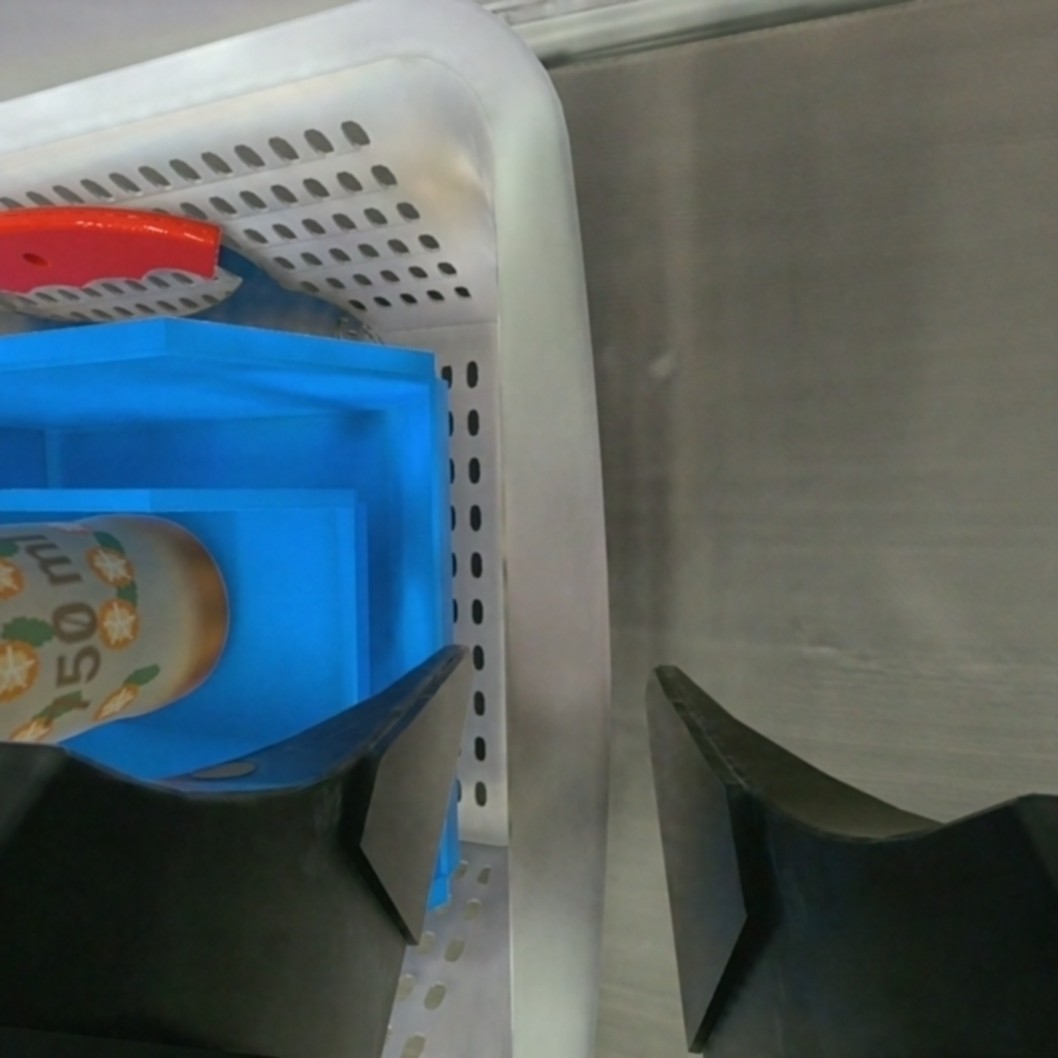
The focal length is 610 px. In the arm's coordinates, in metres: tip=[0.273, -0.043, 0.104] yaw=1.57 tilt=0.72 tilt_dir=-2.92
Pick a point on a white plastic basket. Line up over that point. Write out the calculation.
White plastic basket: at (495, 147)
Where the gripper would land: (613, 592)
Gap right in the image ~ -0.010 m
Gap up in the image ~ 0.101 m
Image right, in the arm's axes = (cos(yaw), sin(yaw)) = (cos(1.57), sin(1.57)) = (0.001, 1.000)
Image up, in the arm's axes = (-sin(yaw), cos(yaw)) = (-1.000, 0.001)
Move = gap right * image right + gap up * image up = -0.010 * (0.001, 1.000) + 0.101 * (-1.000, 0.001) = (-0.101, -0.010) m
Target = tip + move = (0.273, -0.043) + (-0.101, -0.010) = (0.172, -0.053) m
Length of the move = sqrt((-0.101)**2 + (-0.010)**2) = 0.101 m
Lined up already (within 0.02 m)? 0.101 >= 0.02, so no
